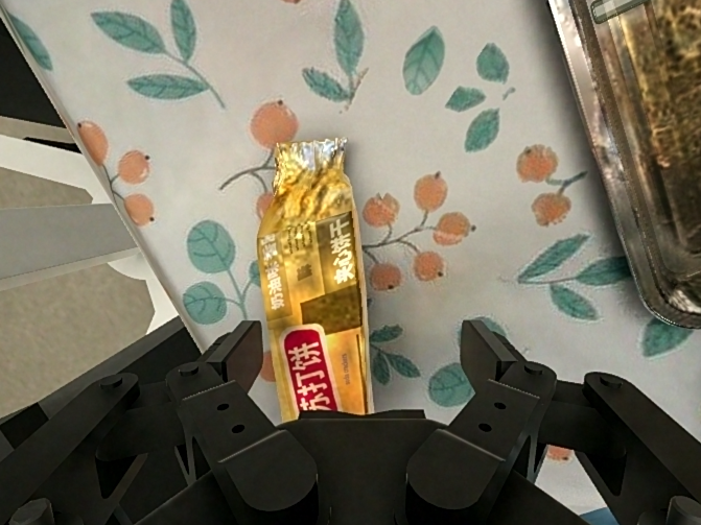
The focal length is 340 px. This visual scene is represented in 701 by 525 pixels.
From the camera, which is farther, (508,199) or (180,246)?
(180,246)

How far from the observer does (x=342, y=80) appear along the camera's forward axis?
0.198 m

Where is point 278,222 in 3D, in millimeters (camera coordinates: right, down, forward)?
(-38, -22, 181)

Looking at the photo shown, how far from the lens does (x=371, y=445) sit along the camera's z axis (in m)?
0.072

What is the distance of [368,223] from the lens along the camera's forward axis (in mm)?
215

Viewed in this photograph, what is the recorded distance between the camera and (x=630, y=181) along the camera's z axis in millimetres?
186

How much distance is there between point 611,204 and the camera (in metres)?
0.180

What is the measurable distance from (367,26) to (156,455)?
1.302 feet

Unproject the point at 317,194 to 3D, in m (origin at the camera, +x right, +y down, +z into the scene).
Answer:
(-0.018, -0.037, 0.180)

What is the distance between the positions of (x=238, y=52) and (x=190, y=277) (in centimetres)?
14.5

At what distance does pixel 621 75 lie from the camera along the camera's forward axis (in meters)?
0.182

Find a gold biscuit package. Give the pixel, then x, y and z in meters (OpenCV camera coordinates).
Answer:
(311,332), at (-0.021, 0.038, 0.189)

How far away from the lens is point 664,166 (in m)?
0.189

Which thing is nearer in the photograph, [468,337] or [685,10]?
[468,337]

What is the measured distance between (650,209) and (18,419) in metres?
0.448

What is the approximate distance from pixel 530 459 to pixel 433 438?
34 mm

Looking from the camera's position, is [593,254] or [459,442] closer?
[459,442]

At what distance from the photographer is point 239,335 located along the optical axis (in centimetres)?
12.7
